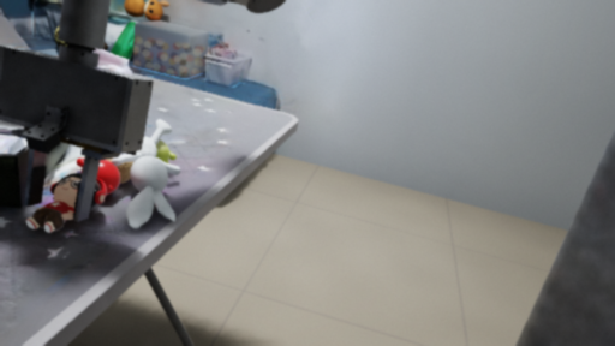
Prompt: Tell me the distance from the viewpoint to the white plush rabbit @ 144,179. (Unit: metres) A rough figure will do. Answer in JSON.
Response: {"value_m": 0.65}

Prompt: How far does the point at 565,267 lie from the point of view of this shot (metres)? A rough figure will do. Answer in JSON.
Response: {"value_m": 0.31}

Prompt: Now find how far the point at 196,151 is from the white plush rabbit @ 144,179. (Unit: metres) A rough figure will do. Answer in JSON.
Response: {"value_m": 0.22}

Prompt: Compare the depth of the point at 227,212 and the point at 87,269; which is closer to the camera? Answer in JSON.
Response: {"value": "point at 87,269"}

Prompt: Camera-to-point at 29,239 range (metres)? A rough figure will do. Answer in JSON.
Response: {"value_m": 0.54}

